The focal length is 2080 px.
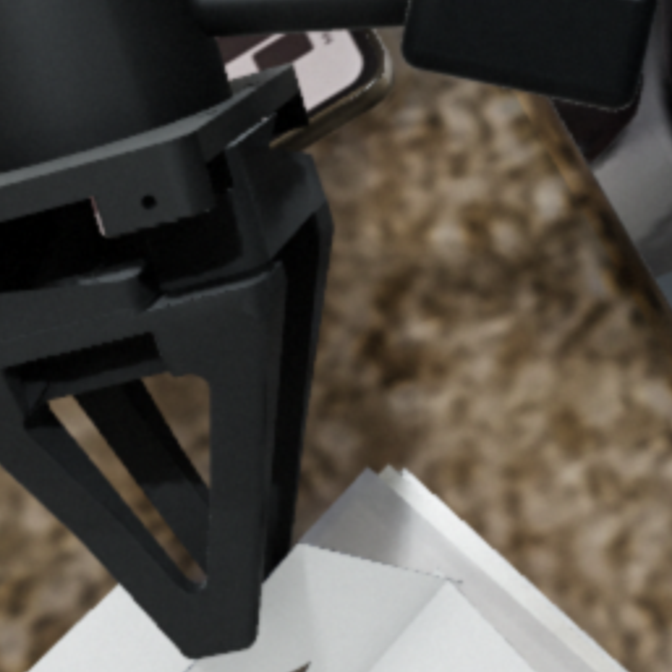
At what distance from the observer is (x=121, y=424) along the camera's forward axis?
431 millimetres

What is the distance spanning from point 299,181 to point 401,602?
0.310ft

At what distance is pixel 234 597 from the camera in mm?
395

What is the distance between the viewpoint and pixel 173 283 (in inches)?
14.54

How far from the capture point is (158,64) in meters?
0.375

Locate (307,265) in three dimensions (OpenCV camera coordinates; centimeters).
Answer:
(-0.6, -1.4, 41.8)

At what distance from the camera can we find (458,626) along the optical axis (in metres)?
0.446

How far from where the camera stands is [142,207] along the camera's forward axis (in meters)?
0.348

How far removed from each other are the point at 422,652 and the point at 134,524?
86 mm

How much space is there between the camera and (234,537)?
390 mm

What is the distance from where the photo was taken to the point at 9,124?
1.221 ft

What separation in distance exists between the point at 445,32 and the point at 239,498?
93 mm

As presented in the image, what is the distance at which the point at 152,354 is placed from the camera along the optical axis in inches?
14.82

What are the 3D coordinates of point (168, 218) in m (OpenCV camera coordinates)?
(-0.028, -0.020, 0.348)

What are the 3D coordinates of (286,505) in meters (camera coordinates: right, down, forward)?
(-0.010, 0.035, 0.428)
